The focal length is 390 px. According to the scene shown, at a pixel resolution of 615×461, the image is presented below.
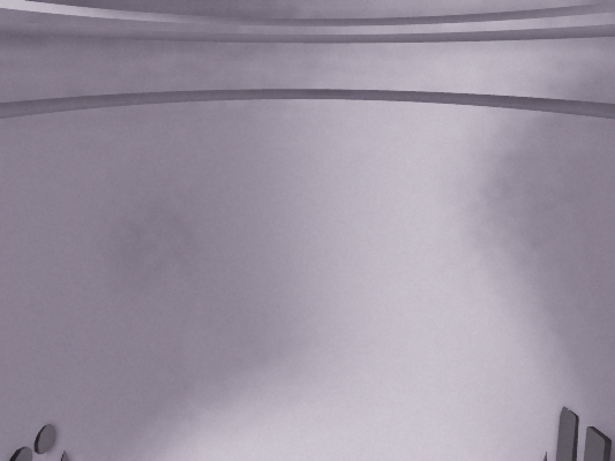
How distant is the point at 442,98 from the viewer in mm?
52

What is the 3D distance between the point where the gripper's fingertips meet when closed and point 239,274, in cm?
2.5

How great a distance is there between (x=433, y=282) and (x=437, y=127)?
24 millimetres

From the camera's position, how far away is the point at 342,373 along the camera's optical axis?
77 mm

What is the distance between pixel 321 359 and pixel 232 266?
0.089 ft

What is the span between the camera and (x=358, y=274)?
2.65 inches

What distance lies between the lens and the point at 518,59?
4.6 cm

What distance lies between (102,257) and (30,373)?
0.60 inches

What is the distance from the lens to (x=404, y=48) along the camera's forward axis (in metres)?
0.05

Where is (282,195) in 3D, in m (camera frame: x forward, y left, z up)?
(0.062, 0.004, 0.006)

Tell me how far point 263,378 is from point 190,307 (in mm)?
24

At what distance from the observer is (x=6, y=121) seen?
1.42 inches

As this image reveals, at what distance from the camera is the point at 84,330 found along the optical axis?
0.05 m

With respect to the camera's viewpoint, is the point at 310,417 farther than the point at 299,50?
Yes

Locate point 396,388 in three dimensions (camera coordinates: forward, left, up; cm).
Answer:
(7.3, -1.7, -3.0)

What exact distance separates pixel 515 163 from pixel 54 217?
0.06m

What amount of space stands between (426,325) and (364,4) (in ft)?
0.16

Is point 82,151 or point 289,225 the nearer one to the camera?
point 82,151

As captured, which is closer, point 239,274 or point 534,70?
point 534,70

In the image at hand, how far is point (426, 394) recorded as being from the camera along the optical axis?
6.9cm

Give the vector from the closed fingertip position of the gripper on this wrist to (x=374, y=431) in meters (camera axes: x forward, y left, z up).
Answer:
(0.014, -0.014, -0.011)

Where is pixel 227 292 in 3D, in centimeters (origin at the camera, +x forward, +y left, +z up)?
(6.6, 1.4, -1.1)

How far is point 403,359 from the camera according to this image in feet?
0.23

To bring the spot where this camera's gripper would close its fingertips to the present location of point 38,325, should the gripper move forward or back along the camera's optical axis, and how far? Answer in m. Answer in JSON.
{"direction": "back", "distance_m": 0.023}

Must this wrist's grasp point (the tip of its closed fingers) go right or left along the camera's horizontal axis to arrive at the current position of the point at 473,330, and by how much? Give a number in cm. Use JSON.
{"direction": "right", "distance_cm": 2.6}
